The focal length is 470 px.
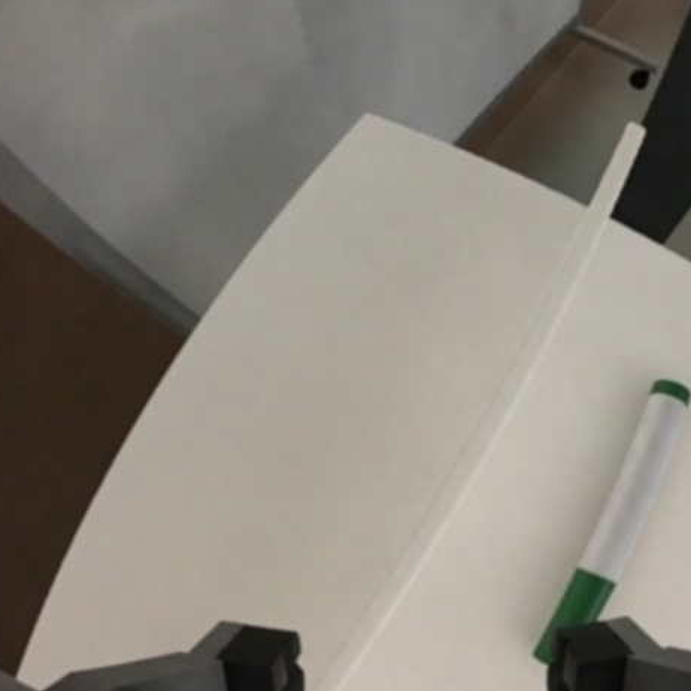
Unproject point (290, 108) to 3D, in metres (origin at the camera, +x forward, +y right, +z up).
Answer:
(0.463, -0.067, 0.251)

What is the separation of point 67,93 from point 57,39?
42 mm

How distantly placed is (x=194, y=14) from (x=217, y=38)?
0.116 ft

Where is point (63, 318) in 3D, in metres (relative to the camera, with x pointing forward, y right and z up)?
(1.126, -0.764, 0.060)

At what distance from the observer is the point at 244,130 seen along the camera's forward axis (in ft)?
1.43

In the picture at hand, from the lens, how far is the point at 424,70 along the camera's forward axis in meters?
0.61

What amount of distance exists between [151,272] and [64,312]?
34.81 inches

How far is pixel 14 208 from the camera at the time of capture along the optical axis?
0.28 meters

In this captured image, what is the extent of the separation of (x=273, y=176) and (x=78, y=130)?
254 mm

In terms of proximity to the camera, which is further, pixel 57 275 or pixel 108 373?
pixel 57 275

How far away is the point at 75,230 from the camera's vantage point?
34.5 cm

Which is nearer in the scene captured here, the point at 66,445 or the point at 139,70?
the point at 139,70

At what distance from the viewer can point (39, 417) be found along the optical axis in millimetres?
1054

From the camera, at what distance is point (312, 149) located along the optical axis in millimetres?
539

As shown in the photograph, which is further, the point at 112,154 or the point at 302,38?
the point at 302,38

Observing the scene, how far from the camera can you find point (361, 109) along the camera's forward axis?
560 mm

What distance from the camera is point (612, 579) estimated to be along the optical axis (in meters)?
0.15
